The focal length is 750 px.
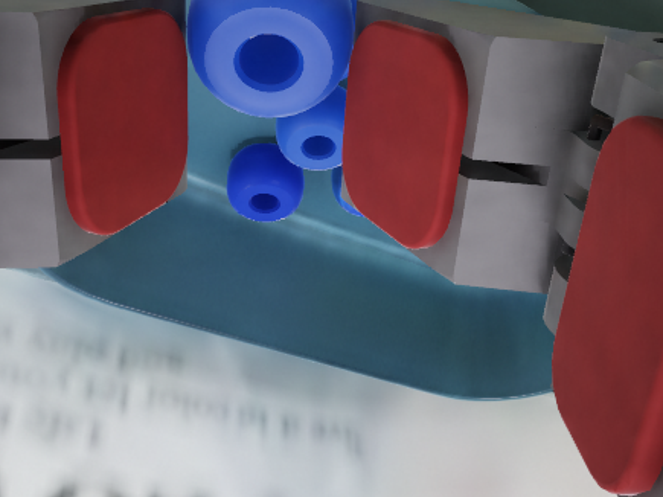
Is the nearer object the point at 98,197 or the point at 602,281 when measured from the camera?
the point at 602,281

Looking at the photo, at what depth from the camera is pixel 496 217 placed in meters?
0.103

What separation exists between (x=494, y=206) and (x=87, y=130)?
0.056m

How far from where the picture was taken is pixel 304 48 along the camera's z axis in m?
0.122

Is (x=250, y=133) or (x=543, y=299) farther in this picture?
(x=543, y=299)

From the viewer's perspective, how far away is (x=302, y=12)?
117 mm

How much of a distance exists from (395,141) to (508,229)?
0.071 ft

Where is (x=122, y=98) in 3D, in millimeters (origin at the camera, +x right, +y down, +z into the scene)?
(-30, -21, 106)

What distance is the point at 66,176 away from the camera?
100mm

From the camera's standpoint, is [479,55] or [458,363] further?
[458,363]

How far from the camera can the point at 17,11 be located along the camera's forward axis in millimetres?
90

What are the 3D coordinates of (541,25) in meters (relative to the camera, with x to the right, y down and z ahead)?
(0.029, -0.031, 0.107)

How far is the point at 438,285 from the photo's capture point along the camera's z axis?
13.44 inches

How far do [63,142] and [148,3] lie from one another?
0.091ft

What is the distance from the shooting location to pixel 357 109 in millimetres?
122

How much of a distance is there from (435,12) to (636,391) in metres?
0.071

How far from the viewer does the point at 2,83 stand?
0.092 meters
